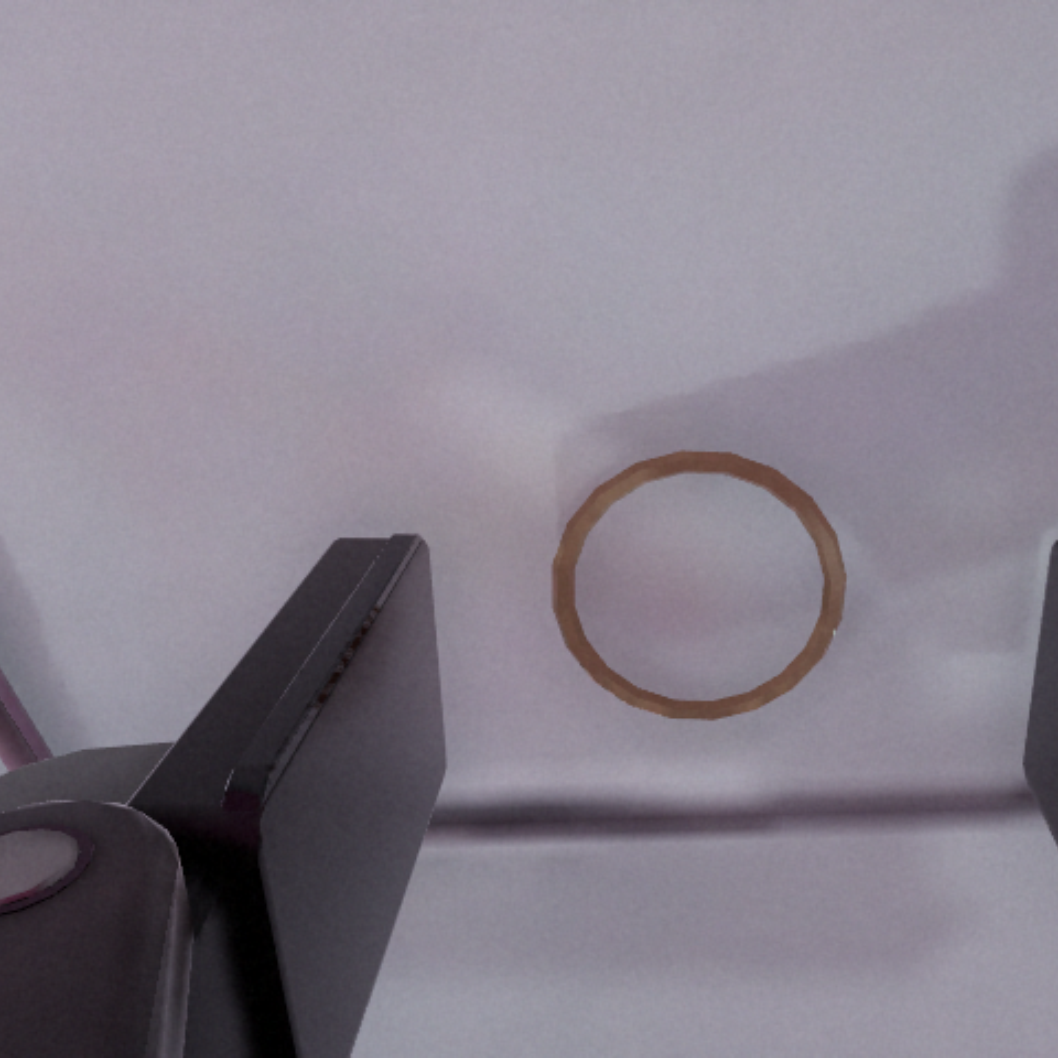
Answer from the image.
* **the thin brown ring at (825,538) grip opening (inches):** 1.0
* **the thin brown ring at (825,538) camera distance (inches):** 3.8
